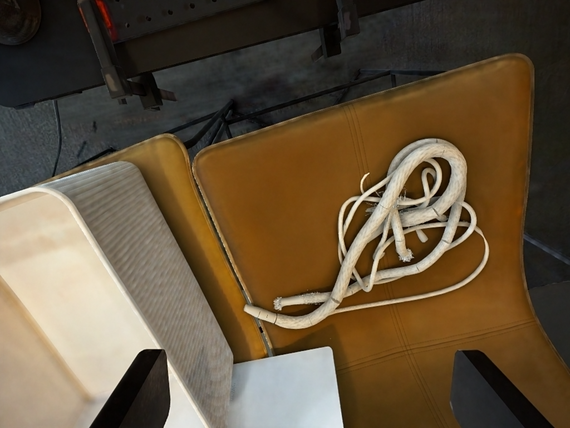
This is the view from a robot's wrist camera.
- closest to cam between point column 0, row 198 and the long white cord located at column 472, row 227? Use a full sentence.
- Looking at point column 0, row 198 and the long white cord located at column 472, row 227, what sits nearer the lens is point column 0, row 198.
- Estimate the camera's range to the white rope located at column 402, row 271. Use a full sentence.
- The range from the camera to the white rope located at column 402, row 271 is 49.2 cm.
- Please report the distance between the lens and point column 494, row 215. Use a full sentence.
- In camera coordinates, point column 494, row 215 has a depth of 47.1 cm.
- Point column 201, row 359: less than 20 cm from camera?
- No
